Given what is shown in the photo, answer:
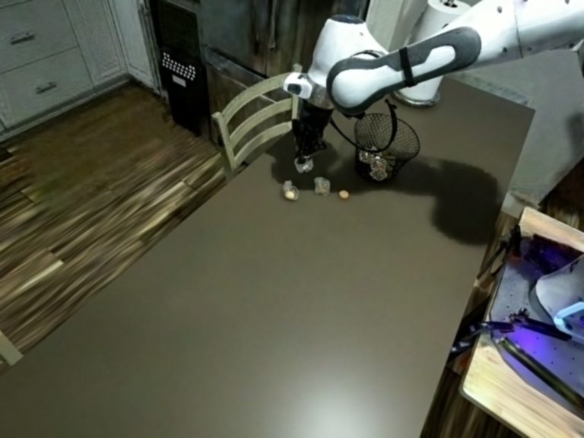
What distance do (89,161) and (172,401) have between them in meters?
2.036

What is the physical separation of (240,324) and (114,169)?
6.091ft

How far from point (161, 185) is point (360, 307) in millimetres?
1716

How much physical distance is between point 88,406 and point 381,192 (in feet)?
2.596

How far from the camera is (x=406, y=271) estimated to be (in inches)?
31.53

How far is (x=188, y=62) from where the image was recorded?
2039 mm

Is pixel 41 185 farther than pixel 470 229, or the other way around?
pixel 41 185

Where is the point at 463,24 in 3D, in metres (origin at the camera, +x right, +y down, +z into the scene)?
(0.265, -0.300, 0.542)

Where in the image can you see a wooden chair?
(233, 161)

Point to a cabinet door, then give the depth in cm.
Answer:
(131, 18), 222.5 cm

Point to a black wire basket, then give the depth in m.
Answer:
(358, 169), 0.982 m

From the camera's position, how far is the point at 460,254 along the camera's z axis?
847 millimetres

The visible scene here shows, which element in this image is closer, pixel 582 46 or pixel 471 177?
pixel 582 46

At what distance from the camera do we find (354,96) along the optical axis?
2.072ft

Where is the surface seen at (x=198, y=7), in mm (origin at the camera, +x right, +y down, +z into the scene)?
(-500, -1127, 1866)

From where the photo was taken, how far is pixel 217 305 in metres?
0.708

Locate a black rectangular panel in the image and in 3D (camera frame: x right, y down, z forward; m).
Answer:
[191,114], at (-0.671, -0.696, 2.335)

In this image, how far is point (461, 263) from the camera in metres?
0.830

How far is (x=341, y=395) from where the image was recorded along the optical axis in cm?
62.2

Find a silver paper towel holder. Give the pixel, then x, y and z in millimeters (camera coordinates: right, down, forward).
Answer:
(403, 101), at (392, -413, 1233)

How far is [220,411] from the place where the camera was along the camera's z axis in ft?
1.934

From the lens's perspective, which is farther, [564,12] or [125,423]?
[125,423]
